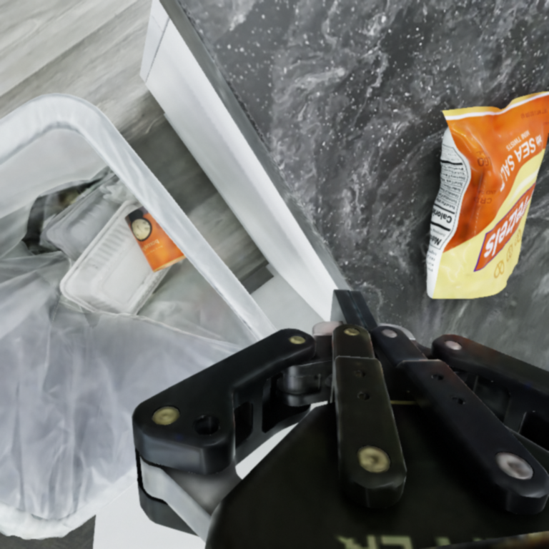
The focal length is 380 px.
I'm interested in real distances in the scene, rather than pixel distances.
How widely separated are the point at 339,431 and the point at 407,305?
9.50 inches

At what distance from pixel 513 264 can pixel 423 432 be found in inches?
10.80

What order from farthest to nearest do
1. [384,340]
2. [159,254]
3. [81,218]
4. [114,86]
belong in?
[114,86], [81,218], [159,254], [384,340]

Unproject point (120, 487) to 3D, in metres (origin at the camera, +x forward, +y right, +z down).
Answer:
(0.465, -0.187, 0.259)

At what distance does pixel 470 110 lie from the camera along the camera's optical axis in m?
0.227

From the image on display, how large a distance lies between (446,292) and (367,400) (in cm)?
21.5

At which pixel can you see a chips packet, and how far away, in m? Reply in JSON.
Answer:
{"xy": [496, 193], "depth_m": 0.233}

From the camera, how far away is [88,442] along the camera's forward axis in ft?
1.591

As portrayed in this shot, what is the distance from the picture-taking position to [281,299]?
102.2 cm

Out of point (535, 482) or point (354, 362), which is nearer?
point (535, 482)

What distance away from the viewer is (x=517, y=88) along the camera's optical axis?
10.35 inches

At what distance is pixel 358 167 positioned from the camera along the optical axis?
24.5 centimetres

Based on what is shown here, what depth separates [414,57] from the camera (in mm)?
231

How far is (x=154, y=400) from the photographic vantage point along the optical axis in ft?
0.291

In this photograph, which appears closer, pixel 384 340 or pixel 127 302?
pixel 384 340

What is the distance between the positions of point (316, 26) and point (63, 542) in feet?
5.696

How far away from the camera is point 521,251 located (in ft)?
1.057

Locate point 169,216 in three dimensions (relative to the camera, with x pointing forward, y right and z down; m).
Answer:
(0.371, -0.102, -0.056)
